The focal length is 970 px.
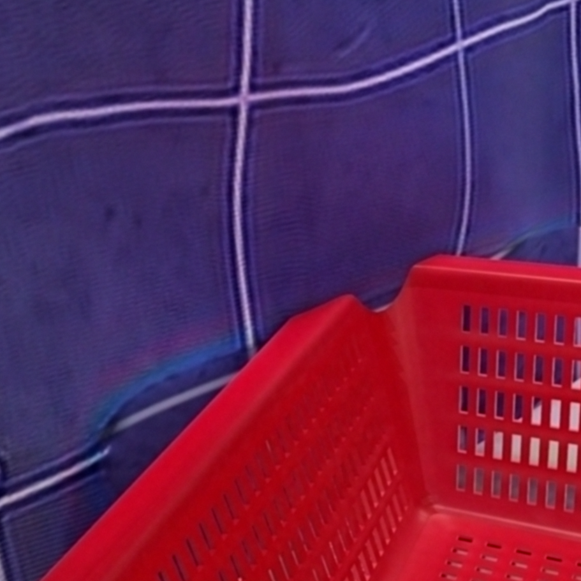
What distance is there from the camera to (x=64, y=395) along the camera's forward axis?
315 mm

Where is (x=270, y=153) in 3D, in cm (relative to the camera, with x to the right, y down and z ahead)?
(-0.7, -4.6, 32.3)

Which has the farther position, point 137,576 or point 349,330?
point 349,330

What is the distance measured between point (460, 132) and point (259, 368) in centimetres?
12.8

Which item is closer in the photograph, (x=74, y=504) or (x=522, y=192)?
(x=74, y=504)

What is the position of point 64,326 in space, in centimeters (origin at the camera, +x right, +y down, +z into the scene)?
(-7.0, 1.1, 30.6)

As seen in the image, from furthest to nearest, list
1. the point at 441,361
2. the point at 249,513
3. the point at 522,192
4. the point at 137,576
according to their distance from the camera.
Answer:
the point at 522,192
the point at 441,361
the point at 249,513
the point at 137,576

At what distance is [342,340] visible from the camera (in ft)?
1.209

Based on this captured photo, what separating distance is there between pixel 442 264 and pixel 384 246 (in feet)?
0.092

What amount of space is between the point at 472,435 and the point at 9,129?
22.5cm

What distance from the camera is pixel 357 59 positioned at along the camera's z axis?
0.332 meters

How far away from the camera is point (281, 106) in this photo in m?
0.314

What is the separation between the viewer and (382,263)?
1.255ft

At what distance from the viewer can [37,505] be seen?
1.062ft

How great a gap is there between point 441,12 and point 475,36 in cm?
2.2

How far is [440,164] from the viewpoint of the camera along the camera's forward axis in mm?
380

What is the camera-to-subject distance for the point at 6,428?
30.5 cm
